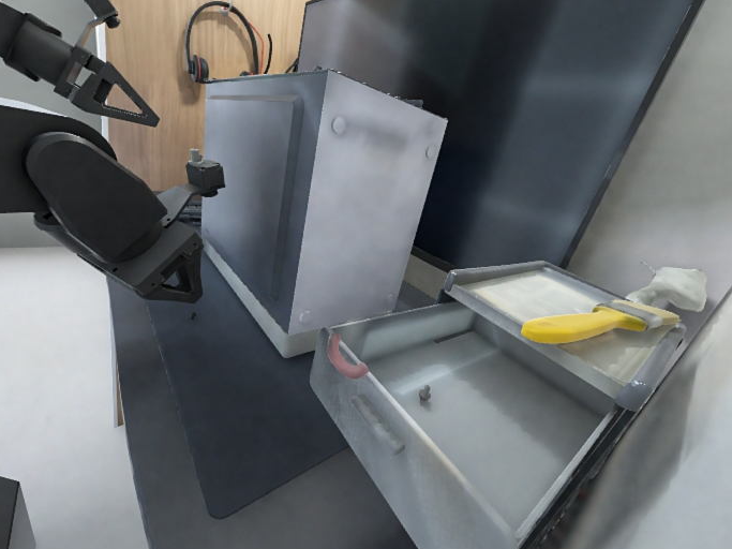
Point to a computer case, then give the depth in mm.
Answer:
(283, 137), 284 mm

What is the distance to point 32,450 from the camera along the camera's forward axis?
0.835m

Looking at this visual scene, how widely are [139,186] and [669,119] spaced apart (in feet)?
1.740

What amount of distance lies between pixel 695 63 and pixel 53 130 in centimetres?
57.1

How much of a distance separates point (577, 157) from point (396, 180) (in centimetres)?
20.4

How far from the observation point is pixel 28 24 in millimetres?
327

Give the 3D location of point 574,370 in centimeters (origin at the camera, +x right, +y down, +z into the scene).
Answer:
(11.5, 5.3, 17.4)

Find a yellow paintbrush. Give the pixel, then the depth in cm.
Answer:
[602,315], 20.9 cm

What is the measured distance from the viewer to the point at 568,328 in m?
0.166

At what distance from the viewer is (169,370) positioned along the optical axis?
28.8cm

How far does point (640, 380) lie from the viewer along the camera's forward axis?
0.517 feet

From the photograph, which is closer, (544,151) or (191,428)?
(191,428)

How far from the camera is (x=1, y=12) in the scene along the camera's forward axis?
303mm

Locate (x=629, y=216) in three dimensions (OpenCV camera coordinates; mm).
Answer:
(319, -73, 377)

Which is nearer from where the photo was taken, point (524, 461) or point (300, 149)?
point (524, 461)

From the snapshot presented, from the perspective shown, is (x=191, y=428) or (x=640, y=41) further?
(x=640, y=41)

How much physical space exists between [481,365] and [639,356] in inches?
3.72

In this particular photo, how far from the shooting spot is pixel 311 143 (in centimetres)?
26.3

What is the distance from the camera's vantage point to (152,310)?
0.361 m
